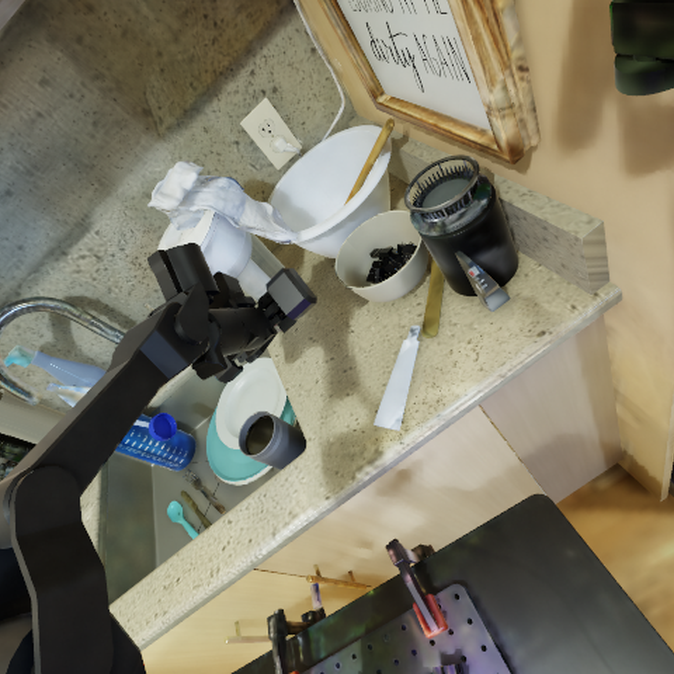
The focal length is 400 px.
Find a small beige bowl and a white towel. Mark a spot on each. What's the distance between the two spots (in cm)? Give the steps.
Small beige bowl: at (389, 235), depth ≈ 70.7 cm
White towel: at (190, 197), depth ≈ 63.2 cm
Gap across the image ≈ 33.4 cm
Depth gap = 70.7 − 63.2 = 7.5 cm
Distance = √(gap across the image² + depth gap²) = √(33.4² + 7.5²) = 34.2 cm
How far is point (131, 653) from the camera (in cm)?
22.2
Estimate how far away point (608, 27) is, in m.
0.267
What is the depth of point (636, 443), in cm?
85.4
